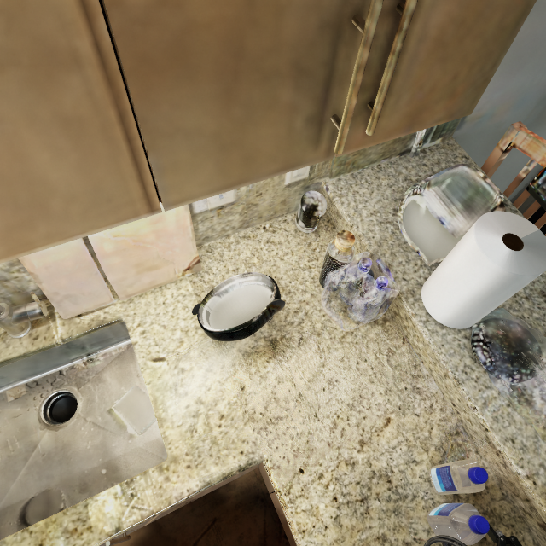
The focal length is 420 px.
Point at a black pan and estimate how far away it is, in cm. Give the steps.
Pixel: (247, 294)
Endpoints: (203, 330), (276, 282)
Span in the image = sqrt((276 - 203)^2 + (330 - 282)^2) = 87 px
True span ≈ 21.4 cm
Depth = focal length * true span / span in the image = 420 * 21.4 / 87 = 103.3 cm
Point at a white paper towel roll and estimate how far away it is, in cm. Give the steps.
Pixel: (479, 289)
Endpoints: (426, 308), (536, 226)
Span in the image = sqrt((536 - 426)^2 + (308 - 226)^2) = 137 px
True span ≈ 30.4 cm
Depth = focal length * true span / span in the image = 420 * 30.4 / 137 = 93.2 cm
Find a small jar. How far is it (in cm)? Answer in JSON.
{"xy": [304, 213], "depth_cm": 116.9}
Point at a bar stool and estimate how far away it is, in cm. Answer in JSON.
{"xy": [517, 129], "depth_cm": 125.1}
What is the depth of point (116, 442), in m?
1.102
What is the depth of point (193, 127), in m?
0.477
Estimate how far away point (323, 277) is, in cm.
113.7
